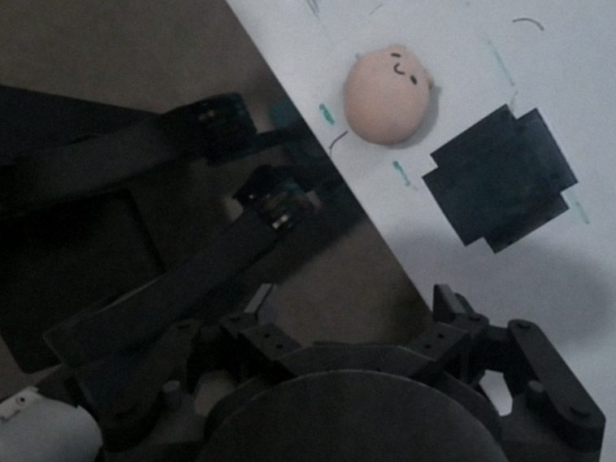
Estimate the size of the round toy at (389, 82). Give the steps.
Actual span: about 9.9 cm
Opposite edges: (375, 143), (399, 43)
Apparent span = sqrt((399 - 375)^2 + (143 - 43)^2) = 103 px
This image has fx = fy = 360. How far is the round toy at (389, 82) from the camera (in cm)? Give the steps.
Distance = focal length * actual span / apparent span = 360 * 9.9 / 103 = 34.6 cm
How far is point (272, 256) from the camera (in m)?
1.221
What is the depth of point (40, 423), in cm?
52.3
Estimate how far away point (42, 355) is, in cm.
79.6
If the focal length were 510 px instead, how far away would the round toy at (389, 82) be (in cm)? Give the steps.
Distance = focal length * actual span / apparent span = 510 * 9.9 / 103 = 49.0 cm
